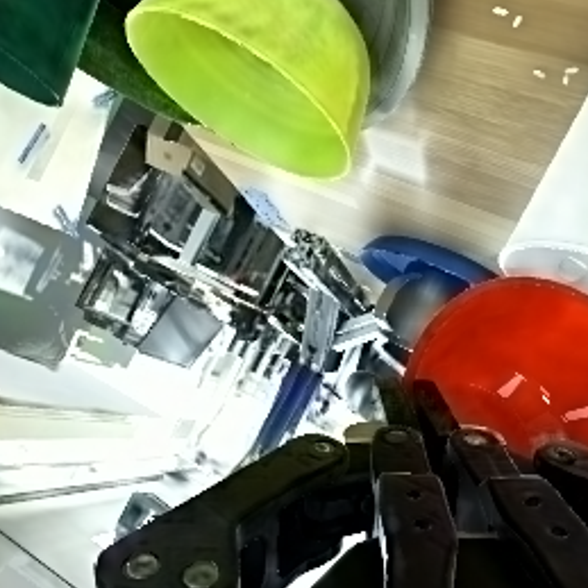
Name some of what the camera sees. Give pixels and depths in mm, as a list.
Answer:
- dark green cup (10, 14): 252 mm
- yellow bowl (196, 28): 302 mm
- blue plate (393, 262): 609 mm

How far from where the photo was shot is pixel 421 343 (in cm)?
16.8

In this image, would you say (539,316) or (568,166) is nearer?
(568,166)

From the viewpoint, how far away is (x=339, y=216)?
0.56 m

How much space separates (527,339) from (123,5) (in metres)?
0.31

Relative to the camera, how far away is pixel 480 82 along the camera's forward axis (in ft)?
0.84

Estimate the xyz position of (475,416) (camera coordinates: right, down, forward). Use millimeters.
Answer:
(77, 53, 219)

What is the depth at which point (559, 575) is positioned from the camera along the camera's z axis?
73mm

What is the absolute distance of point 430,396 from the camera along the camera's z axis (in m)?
0.15

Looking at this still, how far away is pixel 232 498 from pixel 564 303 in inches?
5.94

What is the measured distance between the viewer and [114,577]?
0.254ft

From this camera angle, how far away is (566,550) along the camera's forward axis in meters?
0.08

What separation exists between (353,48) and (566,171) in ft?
0.36

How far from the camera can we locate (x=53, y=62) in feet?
0.89

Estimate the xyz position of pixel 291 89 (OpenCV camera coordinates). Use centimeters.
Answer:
(0.0, -11.3, 32.6)

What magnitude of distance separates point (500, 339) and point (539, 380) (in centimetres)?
2.6

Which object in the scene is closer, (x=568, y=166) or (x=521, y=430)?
(x=568, y=166)
